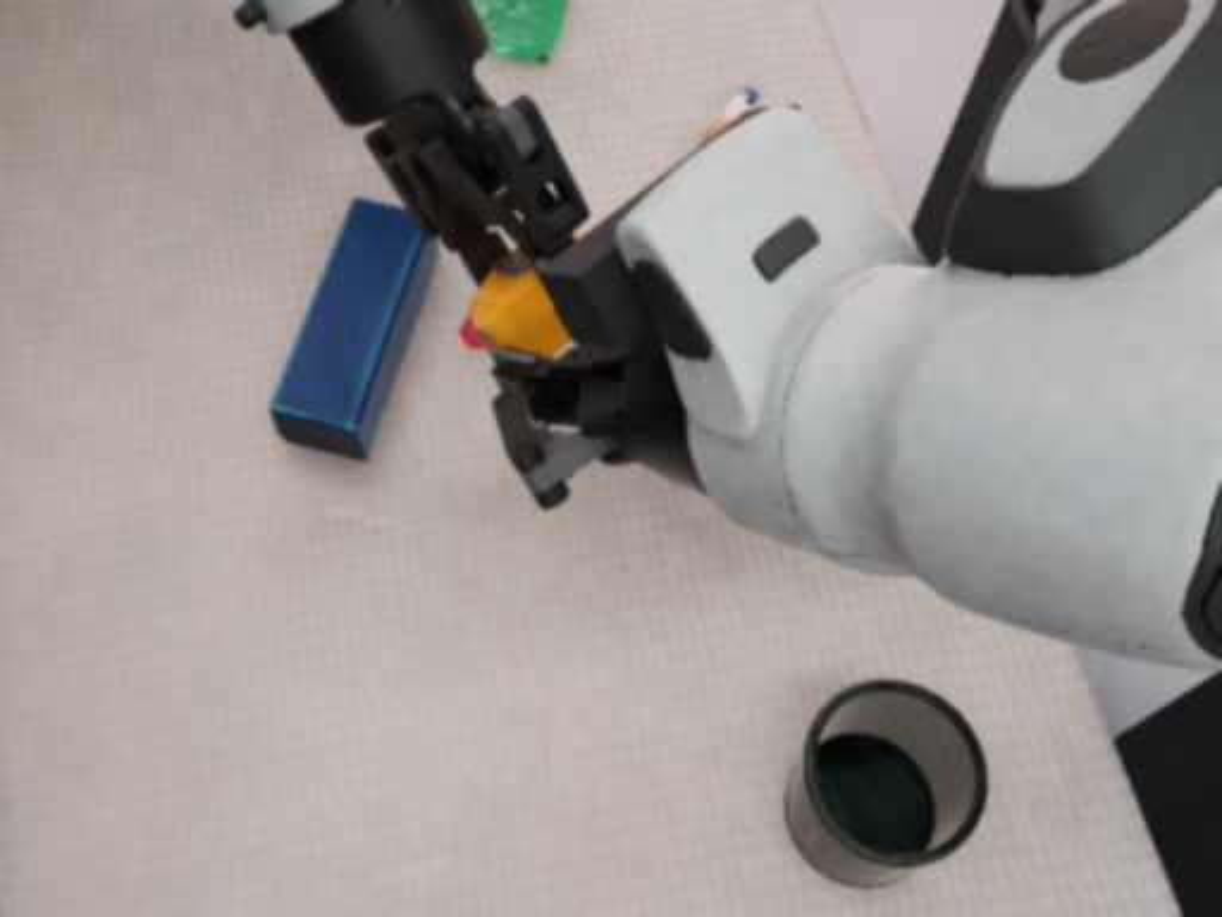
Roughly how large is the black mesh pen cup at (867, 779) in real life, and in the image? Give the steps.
True size ≈ 8.5 cm
Edge pixels: (804, 753), (975, 825)
Apparent size = sqrt((975 - 804)^2 + (825 - 753)^2) = 186 px
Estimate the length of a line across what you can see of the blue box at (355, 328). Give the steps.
True size ≈ 16.0 cm
Edge pixels: (312, 448), (400, 207)
Apparent size = sqrt((400 - 312)^2 + (448 - 207)^2) = 257 px
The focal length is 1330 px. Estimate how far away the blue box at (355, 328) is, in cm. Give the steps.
Depth = focal length * true size / apparent size = 1330 * 16.0 / 257 = 82.8 cm
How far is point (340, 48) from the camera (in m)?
0.54
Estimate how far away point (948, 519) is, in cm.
30.7
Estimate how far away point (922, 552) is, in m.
0.32
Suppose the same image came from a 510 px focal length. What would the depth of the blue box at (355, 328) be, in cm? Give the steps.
Depth = focal length * true size / apparent size = 510 * 16.0 / 257 = 31.8 cm
